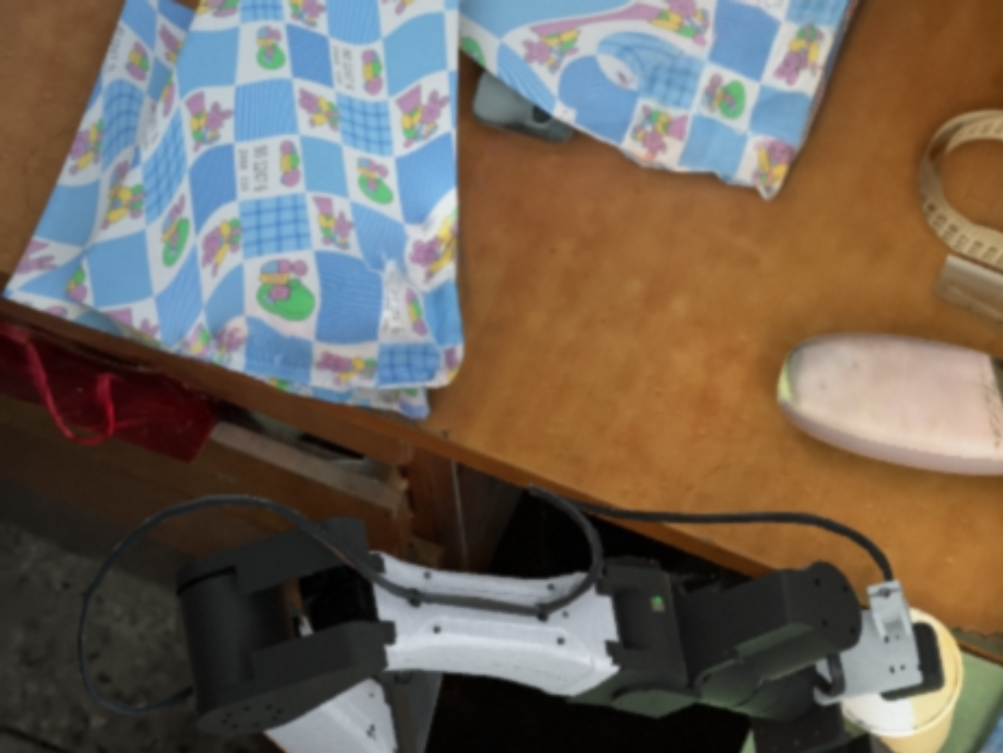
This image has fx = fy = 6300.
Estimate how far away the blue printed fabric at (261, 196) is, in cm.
400.9
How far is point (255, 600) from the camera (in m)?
3.604
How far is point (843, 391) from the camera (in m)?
4.044
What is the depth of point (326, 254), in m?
4.012
